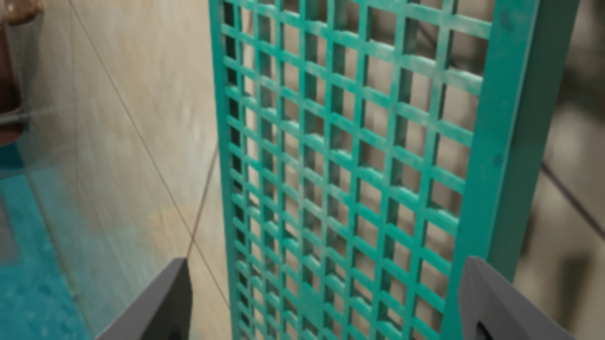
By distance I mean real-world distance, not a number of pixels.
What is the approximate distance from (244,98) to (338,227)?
104 millimetres

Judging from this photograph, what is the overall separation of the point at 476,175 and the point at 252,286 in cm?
24.9

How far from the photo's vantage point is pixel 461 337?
0.237 meters

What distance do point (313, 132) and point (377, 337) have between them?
0.113 m

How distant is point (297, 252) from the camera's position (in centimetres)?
34.0

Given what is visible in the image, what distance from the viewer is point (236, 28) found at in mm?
327

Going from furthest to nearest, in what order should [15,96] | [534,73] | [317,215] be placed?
[15,96] → [317,215] → [534,73]

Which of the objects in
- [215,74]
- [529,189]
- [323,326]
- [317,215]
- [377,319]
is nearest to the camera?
[529,189]

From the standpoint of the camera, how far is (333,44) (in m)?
0.257

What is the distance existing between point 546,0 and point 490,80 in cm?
3.1

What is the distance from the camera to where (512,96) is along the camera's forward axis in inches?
7.27

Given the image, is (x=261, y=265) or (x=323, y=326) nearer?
(x=323, y=326)

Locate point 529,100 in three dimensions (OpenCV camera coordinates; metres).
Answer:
(0.075, -0.023, 0.186)

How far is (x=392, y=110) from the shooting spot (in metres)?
0.235

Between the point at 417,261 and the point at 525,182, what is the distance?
6.3 centimetres

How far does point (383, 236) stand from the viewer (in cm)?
26.4

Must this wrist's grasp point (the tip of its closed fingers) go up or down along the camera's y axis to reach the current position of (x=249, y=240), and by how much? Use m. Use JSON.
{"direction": "down", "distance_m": 0.024}

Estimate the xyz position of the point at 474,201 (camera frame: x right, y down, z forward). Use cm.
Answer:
(6.4, 1.2, 21.1)

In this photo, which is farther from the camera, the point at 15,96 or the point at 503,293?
the point at 15,96

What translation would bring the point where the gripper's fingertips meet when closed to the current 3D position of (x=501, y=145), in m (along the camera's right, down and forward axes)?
(0.063, -0.033, 0.058)

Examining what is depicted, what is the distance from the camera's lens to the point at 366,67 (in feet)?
0.801

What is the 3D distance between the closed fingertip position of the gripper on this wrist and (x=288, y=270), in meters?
0.225

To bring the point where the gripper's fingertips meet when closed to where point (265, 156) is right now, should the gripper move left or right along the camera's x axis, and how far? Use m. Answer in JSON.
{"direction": "left", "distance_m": 0.028}

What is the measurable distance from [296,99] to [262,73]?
0.121 ft

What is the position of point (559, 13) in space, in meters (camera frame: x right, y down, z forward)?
(0.080, -0.049, 0.176)

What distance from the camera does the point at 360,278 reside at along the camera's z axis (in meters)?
0.290

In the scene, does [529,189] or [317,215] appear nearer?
[529,189]
